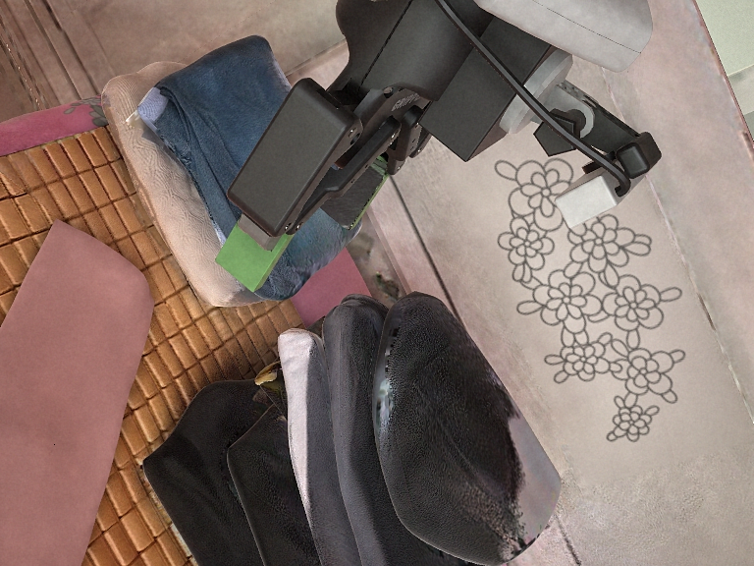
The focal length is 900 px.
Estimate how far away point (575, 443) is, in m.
1.175
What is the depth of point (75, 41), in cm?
146.0
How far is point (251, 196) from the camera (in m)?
0.353
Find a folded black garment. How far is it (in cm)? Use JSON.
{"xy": [477, 449], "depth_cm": 79.9}
